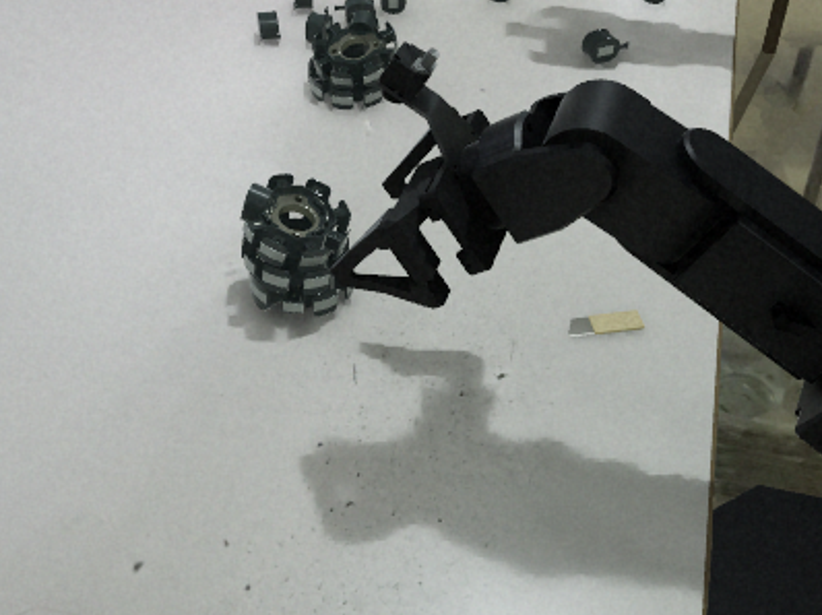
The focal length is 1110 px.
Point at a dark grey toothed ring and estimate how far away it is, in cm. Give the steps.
Position in the image: (286, 246)
Edges: (241, 210), (348, 233)
Span in the image = √((348 − 241)² + (233 − 210)²) = 109 px
Actual span ≈ 8.8 cm
Distance from the camera = focal length × actual span ÷ span in the image = 1110 × 8.8 ÷ 109 = 89.6 cm
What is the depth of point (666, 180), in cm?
62.6
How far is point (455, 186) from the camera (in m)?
0.683
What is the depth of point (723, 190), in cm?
62.4
